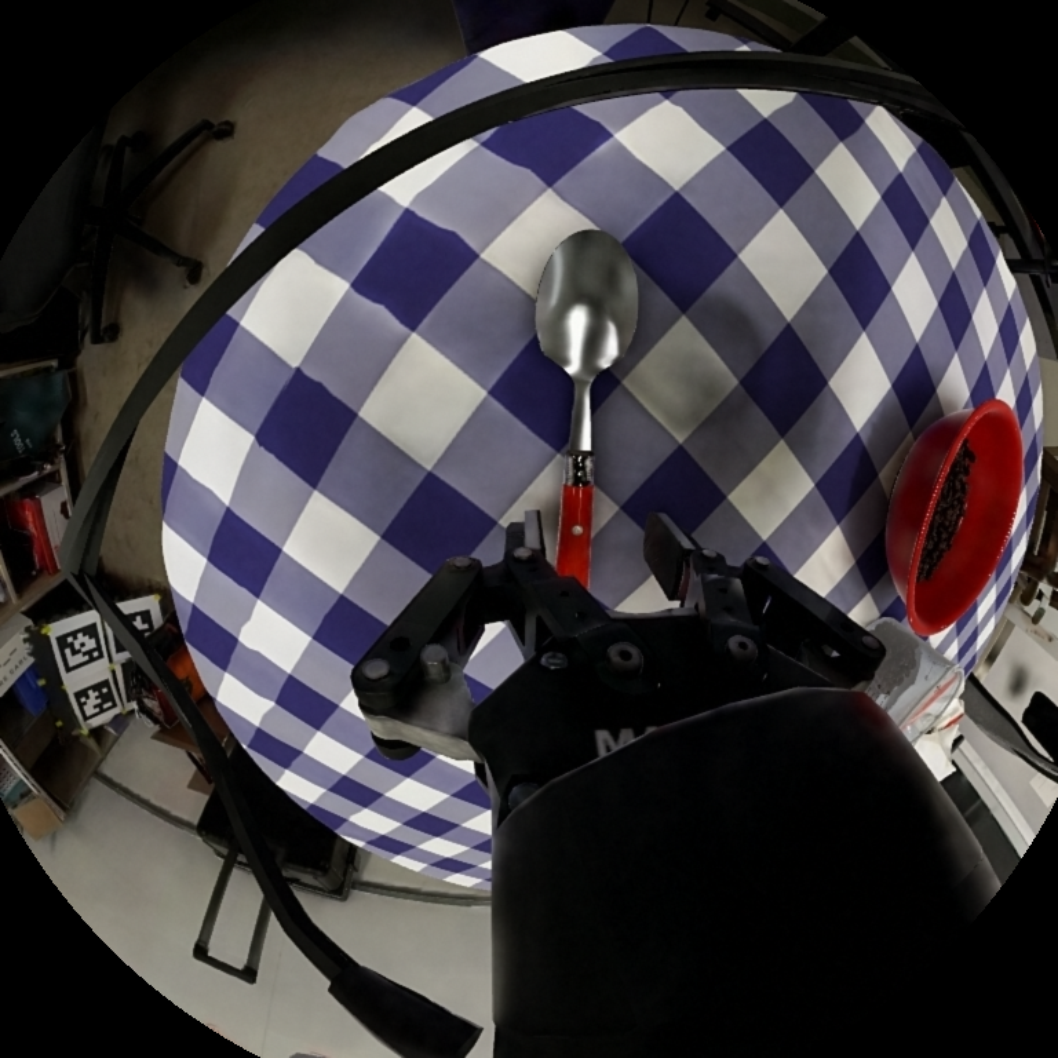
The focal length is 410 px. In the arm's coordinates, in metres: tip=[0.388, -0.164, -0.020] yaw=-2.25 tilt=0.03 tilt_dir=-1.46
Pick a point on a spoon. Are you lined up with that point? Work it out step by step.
Spoon: pixel (568, 313)
Where the gripper would land: (588, 524)
Error right in the image ≈ -0.012 m
Error up in the image ≈ 0.089 m
Image right, in the arm's axes = (cos(yaw), sin(yaw)) = (cos(-2.25), sin(-2.25)) = (-0.628, -0.778)
Image up, in the arm's axes = (-sin(yaw), cos(yaw)) = (0.778, -0.628)
Move = error right × image right + error up × image up = -0.012 × (-0.628, -0.778) + 0.089 × (0.778, -0.628) = (0.077, -0.047) m
New position = tip + move = (0.388, -0.164) + (0.077, -0.047) = (0.465, -0.211) m
Length of the move = √(0.077² + (-0.047)²) = 0.090 m
Lined up (within 0.02 m)? 0.090 ≥ 0.02, so no
